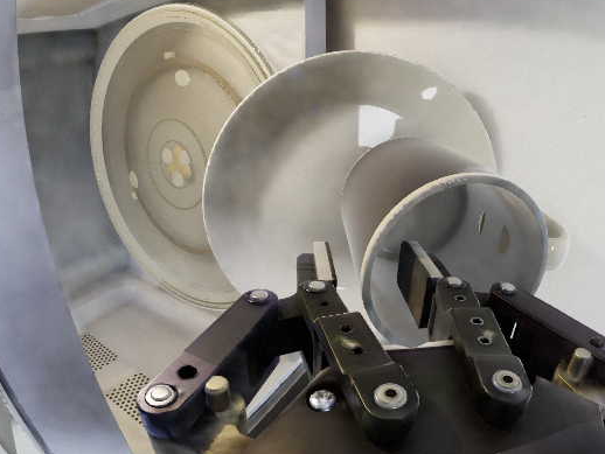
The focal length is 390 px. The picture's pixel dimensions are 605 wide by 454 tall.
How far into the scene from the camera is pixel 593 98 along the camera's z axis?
0.180m

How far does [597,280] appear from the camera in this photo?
21.3 cm

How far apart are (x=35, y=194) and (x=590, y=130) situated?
28.2 centimetres

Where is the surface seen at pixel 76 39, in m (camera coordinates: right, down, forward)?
(-0.234, -0.192, 0.322)

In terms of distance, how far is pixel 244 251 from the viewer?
25.1 cm

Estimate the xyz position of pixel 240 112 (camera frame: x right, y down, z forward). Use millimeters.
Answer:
(-35, -63, 207)

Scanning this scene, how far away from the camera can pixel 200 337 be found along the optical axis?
0.097 metres

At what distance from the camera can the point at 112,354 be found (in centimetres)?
31.8

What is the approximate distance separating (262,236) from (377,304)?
0.103 metres

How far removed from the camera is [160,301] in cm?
38.1

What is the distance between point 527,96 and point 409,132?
0.265ft

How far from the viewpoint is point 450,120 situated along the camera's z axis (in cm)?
22.3

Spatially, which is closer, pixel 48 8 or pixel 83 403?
pixel 83 403

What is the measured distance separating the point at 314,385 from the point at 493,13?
23.2cm

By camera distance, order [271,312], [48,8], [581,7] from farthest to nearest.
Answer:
[48,8] → [581,7] → [271,312]

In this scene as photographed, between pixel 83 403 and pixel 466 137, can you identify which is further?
pixel 466 137

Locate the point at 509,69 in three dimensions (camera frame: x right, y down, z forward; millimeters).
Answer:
(128, -97, 203)

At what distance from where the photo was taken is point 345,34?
25.2cm

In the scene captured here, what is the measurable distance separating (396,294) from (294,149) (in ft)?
0.343

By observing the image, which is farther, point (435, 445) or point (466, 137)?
point (466, 137)

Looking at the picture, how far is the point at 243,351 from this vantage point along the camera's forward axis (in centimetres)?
9.8

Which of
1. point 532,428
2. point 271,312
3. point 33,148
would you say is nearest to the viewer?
point 532,428

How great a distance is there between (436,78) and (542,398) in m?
0.183
